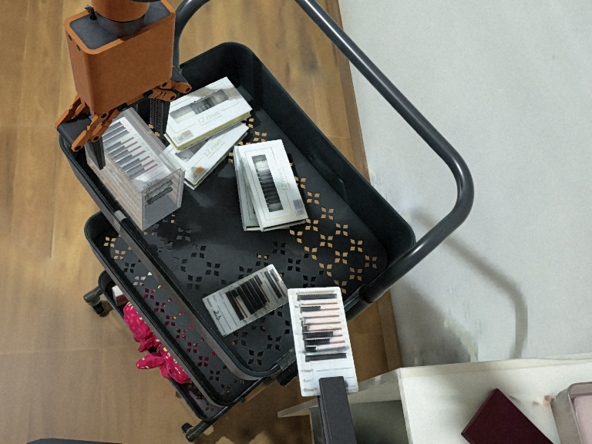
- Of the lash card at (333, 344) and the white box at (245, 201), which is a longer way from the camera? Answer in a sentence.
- Of the lash card at (333, 344) and the white box at (245, 201), the more remote from the camera is the white box.
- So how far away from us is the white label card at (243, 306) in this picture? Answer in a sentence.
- The range from the camera to the white label card at (243, 306) is 677 millimetres.
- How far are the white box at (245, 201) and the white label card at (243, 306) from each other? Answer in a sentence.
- Going straight from the white box at (245, 201) to the white label card at (243, 306) covers 134 millimetres.
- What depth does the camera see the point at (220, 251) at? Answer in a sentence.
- The point at (220, 251) has a depth from the camera of 701 millimetres.
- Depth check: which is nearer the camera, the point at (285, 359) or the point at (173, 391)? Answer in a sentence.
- Depth-wise, of the point at (285, 359) and the point at (173, 391), the nearer is the point at (285, 359).
